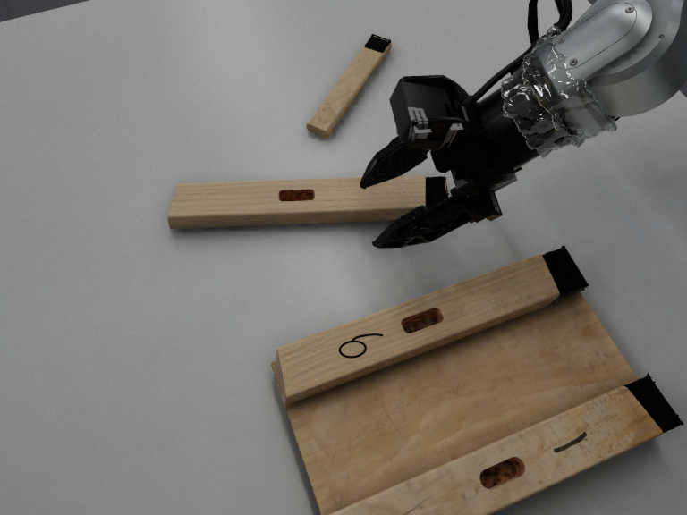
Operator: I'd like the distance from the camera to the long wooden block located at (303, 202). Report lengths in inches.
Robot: 16.5
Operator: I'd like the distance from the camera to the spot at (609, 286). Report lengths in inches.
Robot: 16.2
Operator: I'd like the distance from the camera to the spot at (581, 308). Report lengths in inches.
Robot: 15.0
